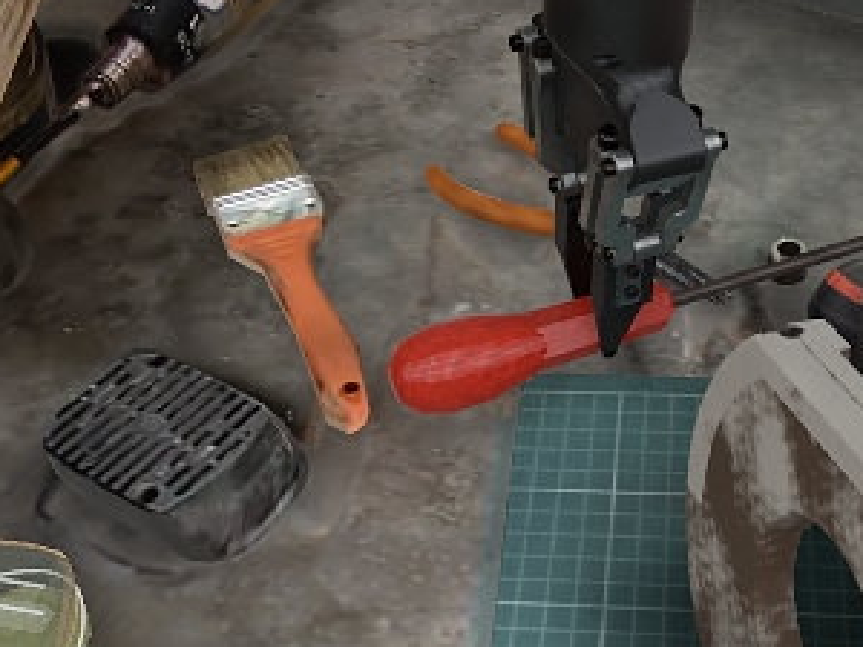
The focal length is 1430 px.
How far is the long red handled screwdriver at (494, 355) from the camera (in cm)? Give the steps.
Real size ≈ 3.1 cm
Edge pixels: (483, 314), (505, 393)
Size in the image = sqrt((505 - 483)^2 + (393 - 314)^2) = 82 px
Distance = focal length * real size / size in the image = 1430 * 3.1 / 82 = 54.1 cm
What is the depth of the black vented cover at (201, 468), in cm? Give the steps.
Real size ≈ 9.2 cm
Edge pixels: (78, 395), (279, 514)
Size in the image = sqrt((279 - 78)^2 + (514 - 395)^2) = 234 px
Distance = focal length * real size / size in the image = 1430 * 9.2 / 234 = 56.2 cm
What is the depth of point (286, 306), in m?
0.629
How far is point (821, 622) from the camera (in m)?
0.512
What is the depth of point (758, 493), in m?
0.428
